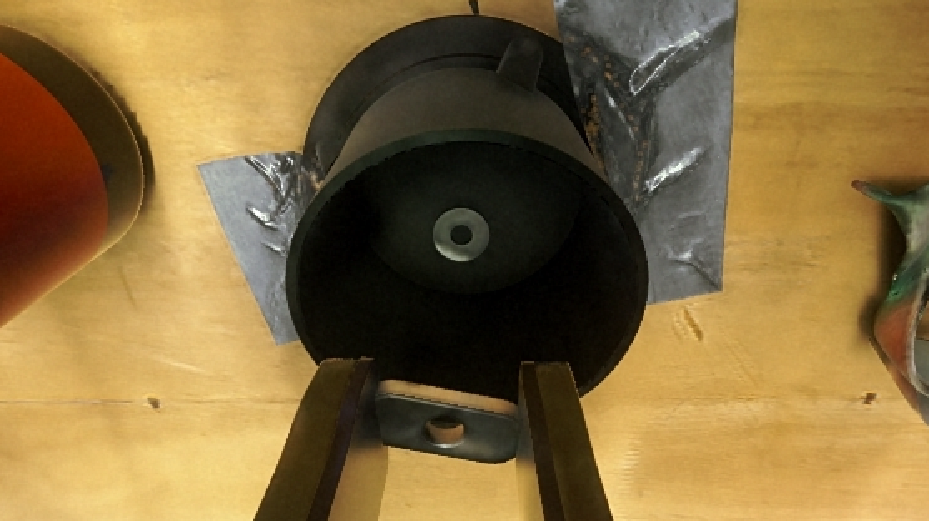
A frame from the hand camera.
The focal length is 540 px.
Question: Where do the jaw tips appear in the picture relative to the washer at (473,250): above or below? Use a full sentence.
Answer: In the picture, the jaw tips are below the washer at (473,250).

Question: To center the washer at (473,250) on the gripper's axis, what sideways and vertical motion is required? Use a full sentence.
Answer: It's 0.5 cm to the right and 2.3 cm down in the gripper's frame.

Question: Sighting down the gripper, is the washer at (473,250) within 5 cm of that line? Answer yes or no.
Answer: yes

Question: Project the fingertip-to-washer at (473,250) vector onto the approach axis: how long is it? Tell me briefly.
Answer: The washer at (473,250): 10.3 cm.

